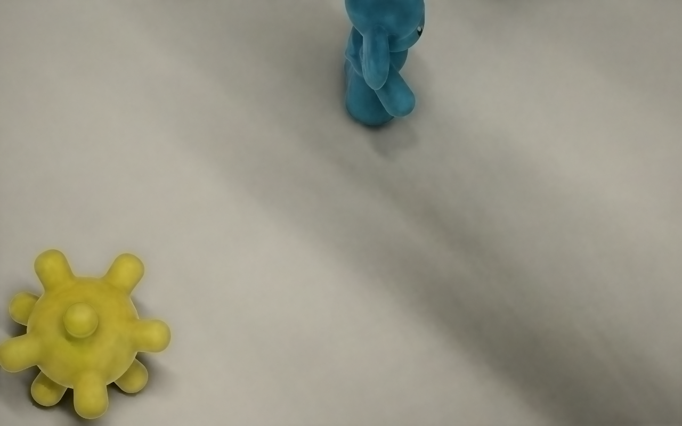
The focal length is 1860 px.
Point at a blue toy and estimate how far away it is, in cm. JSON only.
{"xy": [381, 90], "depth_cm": 88.0}
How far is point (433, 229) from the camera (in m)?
0.887
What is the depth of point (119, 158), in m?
0.898
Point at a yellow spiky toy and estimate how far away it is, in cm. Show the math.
Position in the image: (72, 330)
Opposite edges: (42, 404), (130, 253)
Size in pixels = √((130 − 42)² + (404 − 253)²) = 175 px
Real size ≈ 7.8 cm
Distance from the camera = focal length × real size ÷ size in pixels = 1860 × 7.8 ÷ 175 = 82.9 cm
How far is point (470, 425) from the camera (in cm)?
83.8
